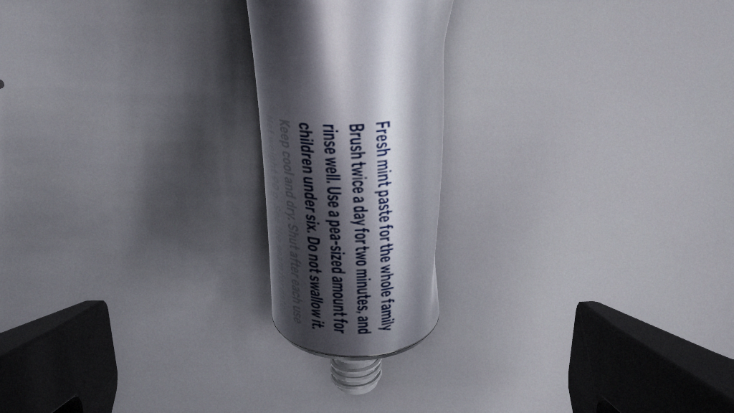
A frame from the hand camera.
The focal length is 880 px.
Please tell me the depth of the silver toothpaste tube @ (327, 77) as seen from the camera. ~143 mm.
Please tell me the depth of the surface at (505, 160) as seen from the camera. ~184 mm.
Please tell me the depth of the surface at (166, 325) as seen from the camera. ~206 mm.
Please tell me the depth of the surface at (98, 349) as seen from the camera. ~117 mm.
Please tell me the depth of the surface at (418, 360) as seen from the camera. ~212 mm.
